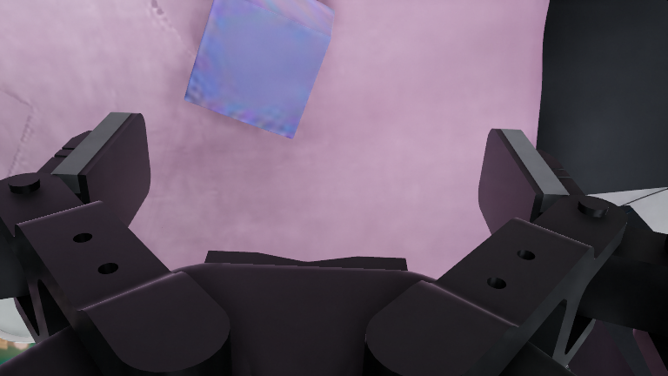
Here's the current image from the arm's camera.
What depth does the camera see the blue cube at <267, 55> at?
32.8 cm

What depth does the camera see the point at <334, 117> at?
42.7 cm

What depth does the camera see the point at <404, 364> at?
5.9 cm

What depth does the camera see the point at <144, 196> at?
14.8 cm

What depth does the camera see the point at <205, 321> at?
6.3 cm

What depth does the camera see the point at <540, 114> at?
102.2 cm

Give me the range from the camera to the point at <483, 76>.
41.4 cm

